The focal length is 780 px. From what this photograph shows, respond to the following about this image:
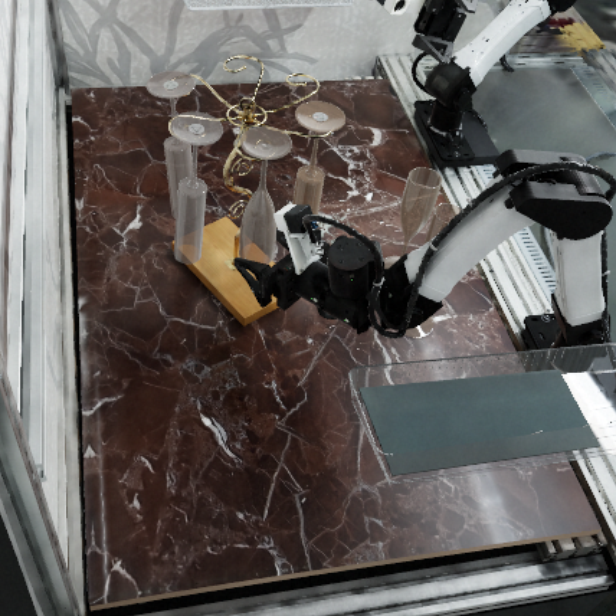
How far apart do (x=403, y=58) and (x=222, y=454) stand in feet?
3.749

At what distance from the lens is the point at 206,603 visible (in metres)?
1.046

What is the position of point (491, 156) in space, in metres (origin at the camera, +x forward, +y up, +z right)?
(1.594, 0.309, 0.371)

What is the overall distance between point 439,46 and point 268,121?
46.6 cm

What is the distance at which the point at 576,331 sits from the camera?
44.73 inches

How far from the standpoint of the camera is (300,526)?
104.9cm

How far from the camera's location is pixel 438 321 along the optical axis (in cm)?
131.7

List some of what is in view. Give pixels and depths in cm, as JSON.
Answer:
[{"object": "clear wine glass", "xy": [252, 232], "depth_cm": 111.2}]

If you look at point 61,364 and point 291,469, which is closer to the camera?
point 291,469

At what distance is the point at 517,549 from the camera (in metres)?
1.152

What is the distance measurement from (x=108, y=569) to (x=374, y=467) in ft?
1.281

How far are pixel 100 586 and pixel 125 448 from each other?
0.647ft

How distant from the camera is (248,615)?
101.3cm

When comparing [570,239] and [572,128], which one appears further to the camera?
[572,128]

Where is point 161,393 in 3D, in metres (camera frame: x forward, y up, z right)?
(1.160, -0.128, -0.220)

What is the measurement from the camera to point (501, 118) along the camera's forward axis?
1.740 m

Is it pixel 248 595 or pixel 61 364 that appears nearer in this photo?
pixel 248 595

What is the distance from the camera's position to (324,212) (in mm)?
1464
